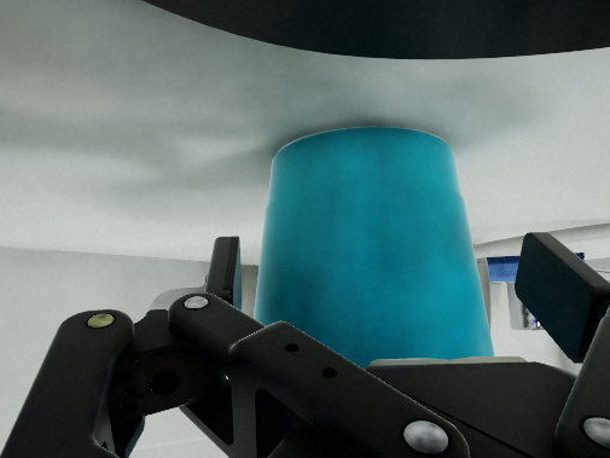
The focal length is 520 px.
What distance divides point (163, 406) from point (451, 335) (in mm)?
76

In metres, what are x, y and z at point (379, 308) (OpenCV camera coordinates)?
(0.020, 0.021, 0.138)

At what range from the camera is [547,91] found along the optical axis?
0.446 ft

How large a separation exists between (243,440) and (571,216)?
0.260 meters

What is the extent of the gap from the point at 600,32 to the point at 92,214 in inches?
9.57

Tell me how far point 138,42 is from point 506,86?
8.9 centimetres

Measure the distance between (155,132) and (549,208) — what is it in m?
0.208

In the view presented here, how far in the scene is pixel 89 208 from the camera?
25.5 centimetres

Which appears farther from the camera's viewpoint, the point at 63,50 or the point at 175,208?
the point at 175,208

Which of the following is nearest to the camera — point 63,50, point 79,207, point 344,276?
point 63,50

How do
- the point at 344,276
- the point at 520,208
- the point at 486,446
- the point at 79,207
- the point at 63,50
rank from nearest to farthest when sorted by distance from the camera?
the point at 486,446 → the point at 63,50 → the point at 344,276 → the point at 79,207 → the point at 520,208

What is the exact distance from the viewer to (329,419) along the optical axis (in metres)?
0.076

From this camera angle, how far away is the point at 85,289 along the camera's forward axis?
39.5 centimetres

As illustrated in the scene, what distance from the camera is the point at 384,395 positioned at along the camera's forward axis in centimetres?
7.8

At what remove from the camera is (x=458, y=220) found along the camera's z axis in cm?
15.7

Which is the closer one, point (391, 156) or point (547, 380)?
point (547, 380)

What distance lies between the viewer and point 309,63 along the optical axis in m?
0.119

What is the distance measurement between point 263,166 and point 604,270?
74.2 centimetres

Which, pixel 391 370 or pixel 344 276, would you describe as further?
pixel 344 276

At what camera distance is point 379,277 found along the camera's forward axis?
140 millimetres

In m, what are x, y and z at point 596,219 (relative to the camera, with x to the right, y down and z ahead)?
(0.168, -0.006, 0.304)

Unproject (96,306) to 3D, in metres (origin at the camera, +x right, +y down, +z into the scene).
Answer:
(-0.161, 0.059, 0.398)

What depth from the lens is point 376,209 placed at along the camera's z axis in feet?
0.479
